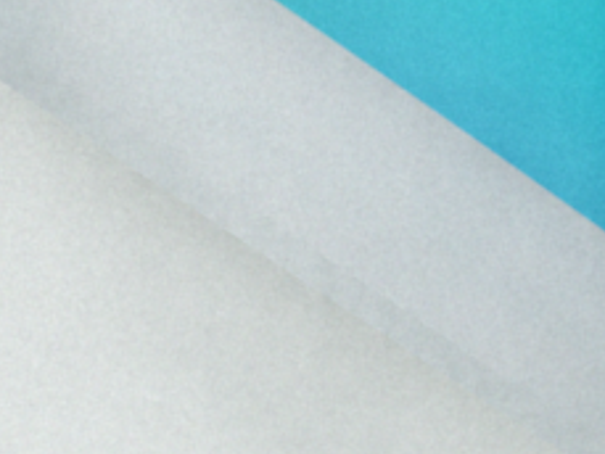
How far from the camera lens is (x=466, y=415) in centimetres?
17.1

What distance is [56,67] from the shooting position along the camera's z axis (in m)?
0.114

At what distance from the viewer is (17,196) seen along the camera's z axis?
0.513 feet

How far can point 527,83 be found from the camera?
0.406 ft

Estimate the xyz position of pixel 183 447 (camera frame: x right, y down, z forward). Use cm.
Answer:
(-1.3, 2.5, 17.3)

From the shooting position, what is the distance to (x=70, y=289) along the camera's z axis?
0.162m

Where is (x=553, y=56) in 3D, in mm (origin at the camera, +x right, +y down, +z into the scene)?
(20, -14, 123)

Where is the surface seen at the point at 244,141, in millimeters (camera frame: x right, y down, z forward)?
(-5, -7, 120)

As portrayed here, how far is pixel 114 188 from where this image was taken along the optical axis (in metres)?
0.156

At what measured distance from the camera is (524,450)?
0.570 ft

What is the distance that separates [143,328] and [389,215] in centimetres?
4.9

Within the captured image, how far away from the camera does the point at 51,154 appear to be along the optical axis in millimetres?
154

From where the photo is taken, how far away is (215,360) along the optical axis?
0.167 metres
